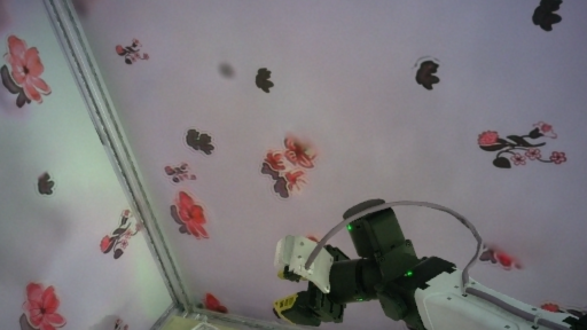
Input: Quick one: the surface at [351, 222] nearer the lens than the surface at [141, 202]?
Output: Yes
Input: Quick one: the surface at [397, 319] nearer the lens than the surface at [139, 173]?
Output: Yes
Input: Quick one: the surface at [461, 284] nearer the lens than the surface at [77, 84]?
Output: Yes
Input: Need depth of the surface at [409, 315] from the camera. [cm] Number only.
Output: 71.2
